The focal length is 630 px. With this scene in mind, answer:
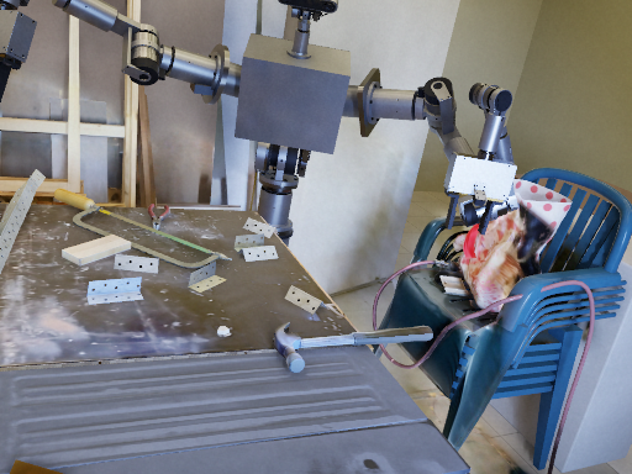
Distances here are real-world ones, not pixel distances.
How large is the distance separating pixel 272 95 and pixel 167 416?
3.468 feet

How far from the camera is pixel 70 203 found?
1474 mm

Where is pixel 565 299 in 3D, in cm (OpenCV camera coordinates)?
(75.4, 18.8, 189.6)

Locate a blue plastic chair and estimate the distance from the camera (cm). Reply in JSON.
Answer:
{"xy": [519, 365], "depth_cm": 198.0}

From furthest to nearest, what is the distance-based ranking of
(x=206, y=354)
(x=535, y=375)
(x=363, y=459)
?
(x=535, y=375)
(x=206, y=354)
(x=363, y=459)

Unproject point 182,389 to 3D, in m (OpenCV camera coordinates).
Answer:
(-0.196, 0.223, 0.919)

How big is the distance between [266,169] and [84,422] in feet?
3.859

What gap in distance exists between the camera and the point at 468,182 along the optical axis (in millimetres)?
1424

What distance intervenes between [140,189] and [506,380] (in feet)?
4.859

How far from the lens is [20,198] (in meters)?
1.406

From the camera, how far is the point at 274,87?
168.8 cm

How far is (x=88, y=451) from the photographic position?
0.772 m

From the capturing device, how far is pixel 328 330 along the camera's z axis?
3.803 feet

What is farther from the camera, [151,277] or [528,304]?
[528,304]

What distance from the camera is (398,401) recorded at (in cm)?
98.7

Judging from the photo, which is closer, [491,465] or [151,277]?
[151,277]

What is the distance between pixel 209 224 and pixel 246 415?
2.392 ft

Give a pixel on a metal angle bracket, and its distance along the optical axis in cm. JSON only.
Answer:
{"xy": [147, 266], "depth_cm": 124.8}

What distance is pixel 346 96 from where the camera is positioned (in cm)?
175.7
